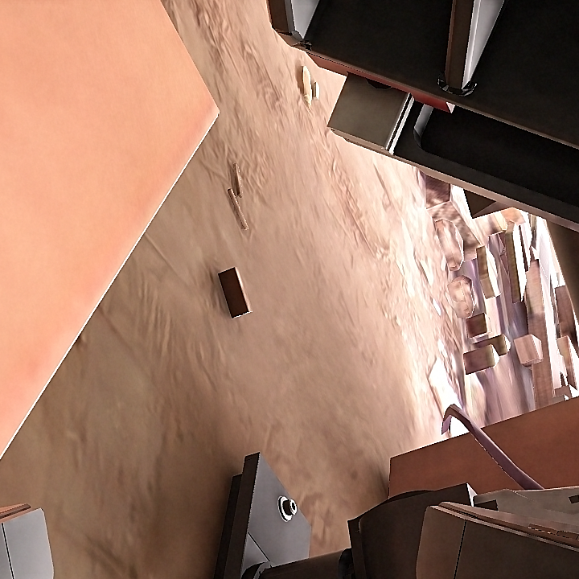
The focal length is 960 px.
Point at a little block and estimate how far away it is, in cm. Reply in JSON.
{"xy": [237, 308], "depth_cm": 68.6}
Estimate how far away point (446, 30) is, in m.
0.117
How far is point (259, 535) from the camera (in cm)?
56.4
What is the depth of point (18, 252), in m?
0.208
